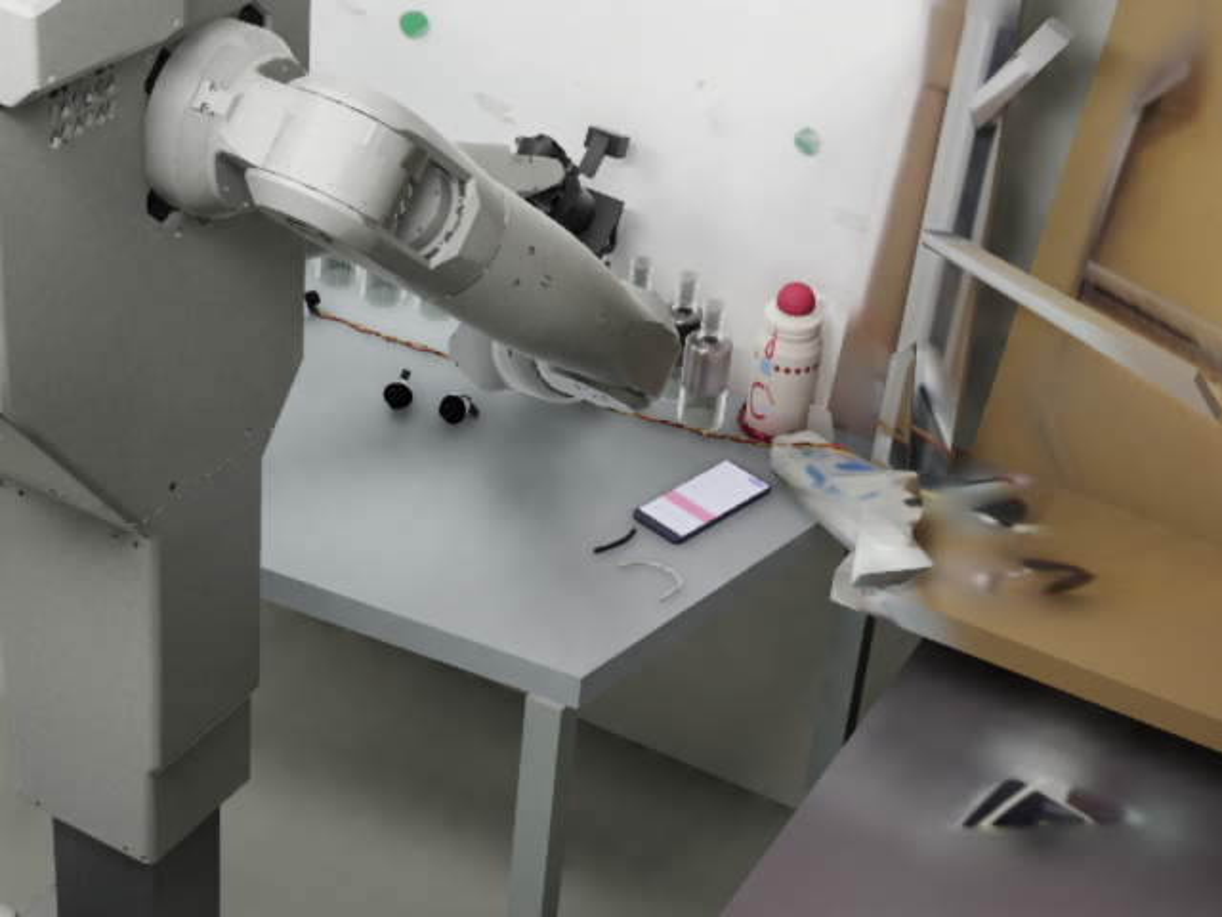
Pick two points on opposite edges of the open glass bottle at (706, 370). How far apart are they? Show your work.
True size: about 15.2 cm
Edges: (699, 427), (715, 298)
Apparent size = sqrt((715 - 699)^2 + (427 - 298)^2) = 130 px
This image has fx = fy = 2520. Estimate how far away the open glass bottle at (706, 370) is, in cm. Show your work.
Distance from the camera = focal length * true size / apparent size = 2520 * 15.2 / 130 = 294.6 cm
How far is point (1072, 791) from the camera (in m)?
2.80
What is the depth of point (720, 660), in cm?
340.1
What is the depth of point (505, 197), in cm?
203.9
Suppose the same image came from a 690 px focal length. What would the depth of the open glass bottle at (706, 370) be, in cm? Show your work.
Distance from the camera = focal length * true size / apparent size = 690 * 15.2 / 130 = 80.7 cm
